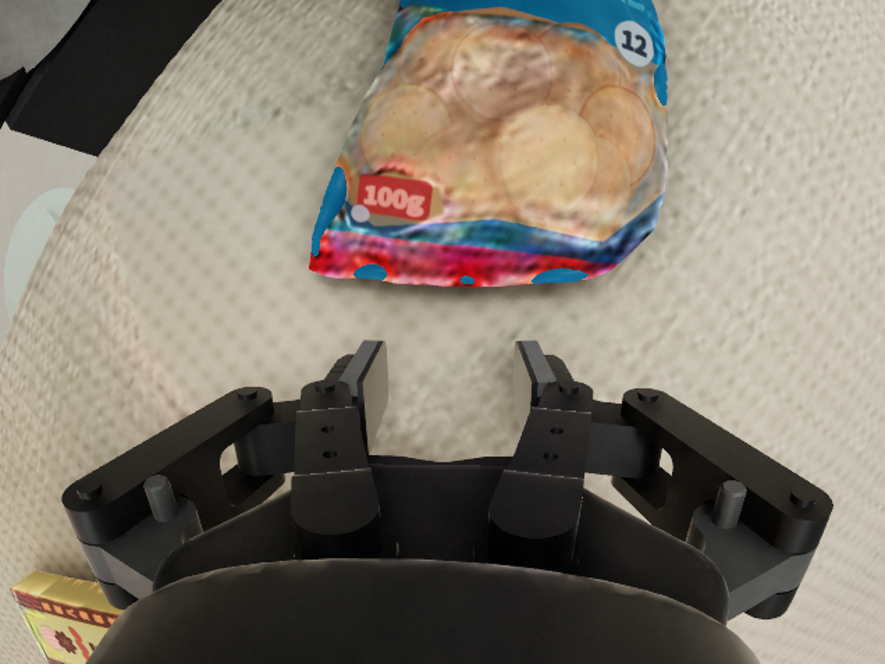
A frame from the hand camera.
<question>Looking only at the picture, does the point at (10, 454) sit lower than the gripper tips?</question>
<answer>yep</answer>
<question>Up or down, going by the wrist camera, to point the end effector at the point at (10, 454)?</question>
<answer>down</answer>
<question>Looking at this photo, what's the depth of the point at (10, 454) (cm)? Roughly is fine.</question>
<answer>19</answer>
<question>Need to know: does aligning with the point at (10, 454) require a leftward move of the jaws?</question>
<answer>yep</answer>
